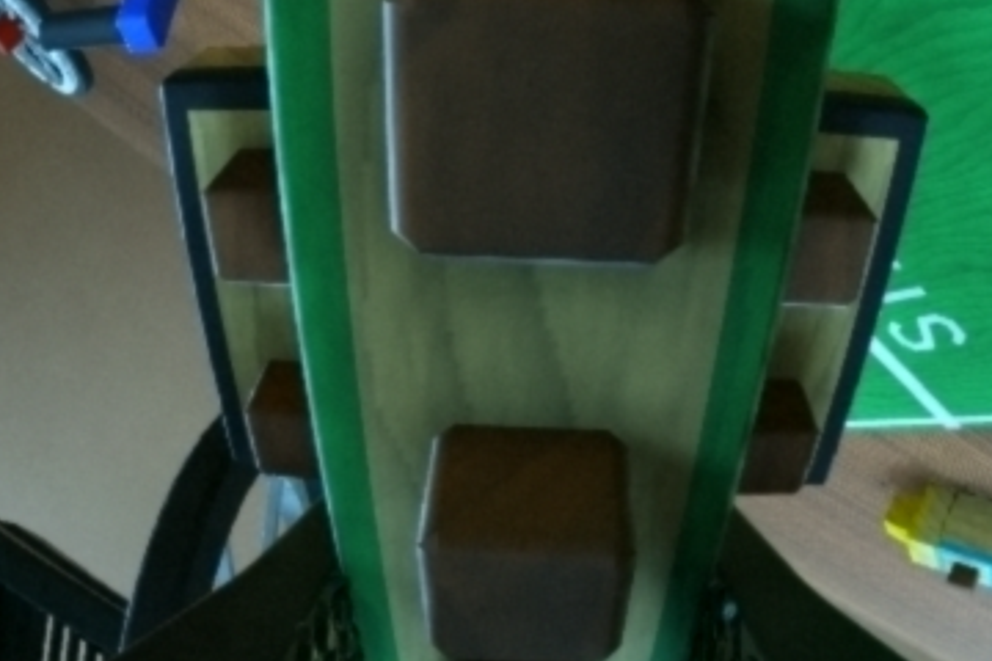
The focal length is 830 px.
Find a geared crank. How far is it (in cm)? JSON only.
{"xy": [141, 17], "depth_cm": 26.9}
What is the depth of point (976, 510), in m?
0.345
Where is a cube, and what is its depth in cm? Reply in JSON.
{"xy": [971, 535], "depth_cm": 33.9}
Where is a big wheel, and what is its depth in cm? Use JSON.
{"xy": [4, 23], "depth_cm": 44.1}
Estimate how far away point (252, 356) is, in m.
0.112
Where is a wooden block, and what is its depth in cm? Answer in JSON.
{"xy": [640, 114], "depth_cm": 3.3}
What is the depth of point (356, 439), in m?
0.057
